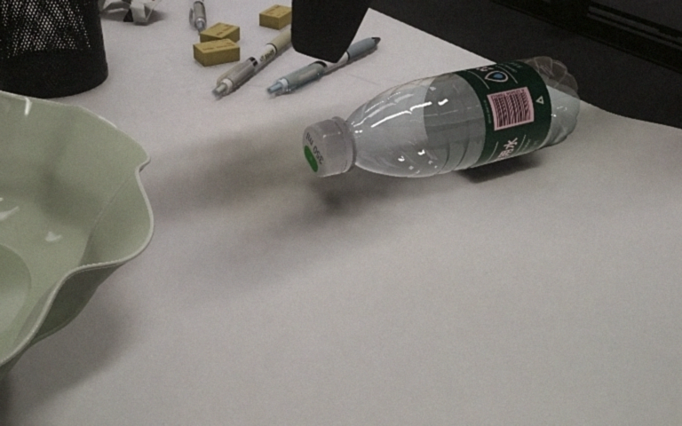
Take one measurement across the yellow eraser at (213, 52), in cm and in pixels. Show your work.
Real size: about 3.8 cm
Edges: (193, 56), (239, 49)
Size in pixels = sqrt((239 - 193)^2 + (56 - 49)^2) = 47 px
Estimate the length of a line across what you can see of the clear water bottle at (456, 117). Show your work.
Real size: about 5.8 cm
Edges: (447, 72), (467, 168)
Size in pixels = sqrt((467 - 447)^2 + (168 - 72)^2) = 98 px
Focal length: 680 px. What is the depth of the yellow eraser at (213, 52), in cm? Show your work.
Distance from the camera = focal length * real size / size in pixels = 680 * 3.8 / 47 = 55.0 cm
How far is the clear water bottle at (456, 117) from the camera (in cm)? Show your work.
Distance from the camera = focal length * real size / size in pixels = 680 * 5.8 / 98 = 40.2 cm
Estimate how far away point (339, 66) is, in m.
0.56
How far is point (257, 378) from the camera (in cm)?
28.1
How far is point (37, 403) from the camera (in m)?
0.26
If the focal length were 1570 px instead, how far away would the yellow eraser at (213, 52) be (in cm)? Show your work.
Distance from the camera = focal length * real size / size in pixels = 1570 * 3.8 / 47 = 126.9 cm
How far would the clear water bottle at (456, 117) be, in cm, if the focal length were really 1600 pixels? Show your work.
Distance from the camera = focal length * real size / size in pixels = 1600 * 5.8 / 98 = 94.7 cm
